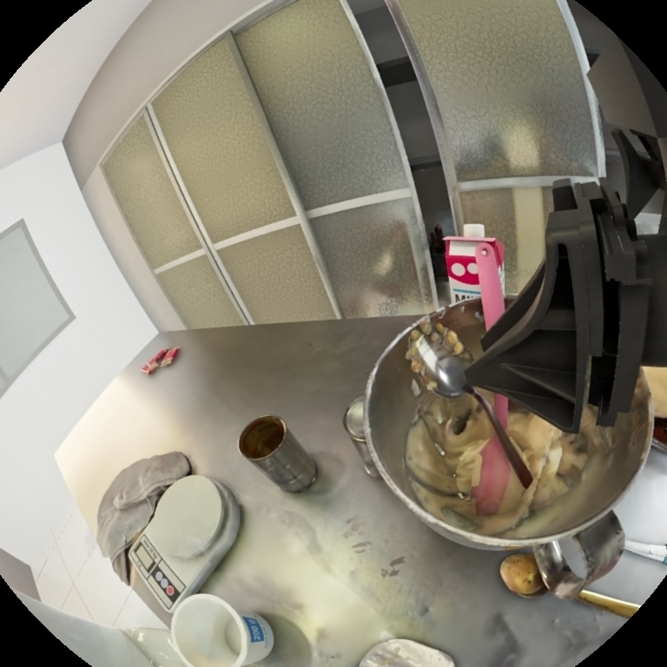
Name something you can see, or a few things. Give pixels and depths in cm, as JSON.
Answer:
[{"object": "empty white plastic tub", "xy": [227, 632], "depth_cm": 18.7}, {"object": "white kitchen scale", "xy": [183, 544], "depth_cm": 27.3}, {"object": "crumpled cloth", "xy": [130, 485], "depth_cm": 39.2}, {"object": "open tin can", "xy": [270, 458], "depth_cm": 29.5}, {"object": "steel spoon", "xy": [432, 353], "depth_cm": 20.4}]

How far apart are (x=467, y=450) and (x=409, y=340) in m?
0.187

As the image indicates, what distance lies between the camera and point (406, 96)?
117.7 cm

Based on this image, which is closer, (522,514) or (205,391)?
(522,514)

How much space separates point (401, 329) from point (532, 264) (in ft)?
3.139

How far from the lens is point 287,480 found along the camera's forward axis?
326mm

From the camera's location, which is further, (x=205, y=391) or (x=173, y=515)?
(x=205, y=391)

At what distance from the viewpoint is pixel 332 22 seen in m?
0.668

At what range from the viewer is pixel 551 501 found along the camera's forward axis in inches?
7.24

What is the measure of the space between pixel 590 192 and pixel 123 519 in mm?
677

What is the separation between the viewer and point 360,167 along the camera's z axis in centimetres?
111.4

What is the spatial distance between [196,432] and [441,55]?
1423mm

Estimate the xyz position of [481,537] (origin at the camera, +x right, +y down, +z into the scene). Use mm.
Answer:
(72, 99, 99)

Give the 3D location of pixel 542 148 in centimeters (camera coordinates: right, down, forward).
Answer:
(81.3, -72.2, 72.2)

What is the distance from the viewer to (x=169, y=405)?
617 millimetres

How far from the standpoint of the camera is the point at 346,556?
25.8 cm

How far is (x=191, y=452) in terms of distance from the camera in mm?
468

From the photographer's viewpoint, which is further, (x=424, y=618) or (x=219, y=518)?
(x=219, y=518)
